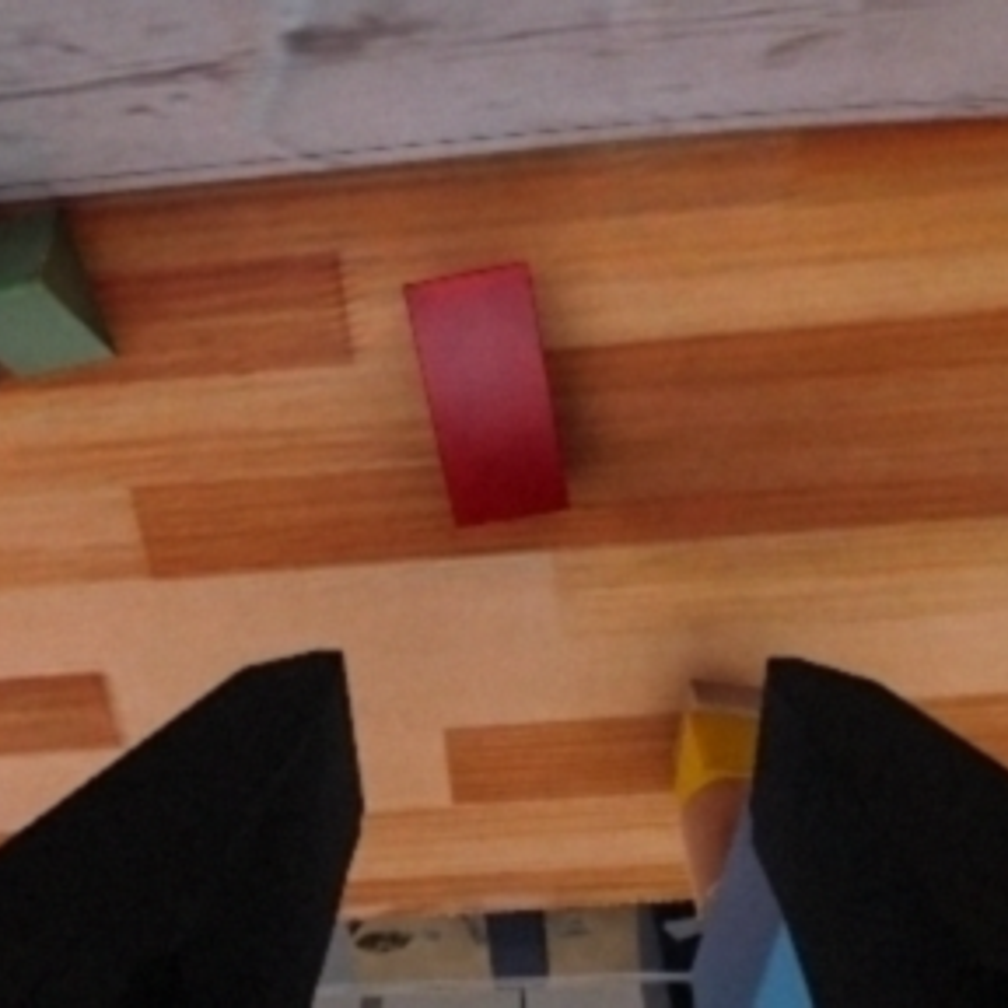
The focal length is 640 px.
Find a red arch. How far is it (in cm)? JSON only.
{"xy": [523, 474], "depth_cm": 15.9}
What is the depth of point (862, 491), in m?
0.190
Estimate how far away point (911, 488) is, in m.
0.190
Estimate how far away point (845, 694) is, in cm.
6.5
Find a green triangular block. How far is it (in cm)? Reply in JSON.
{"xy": [19, 267], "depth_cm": 16.0}
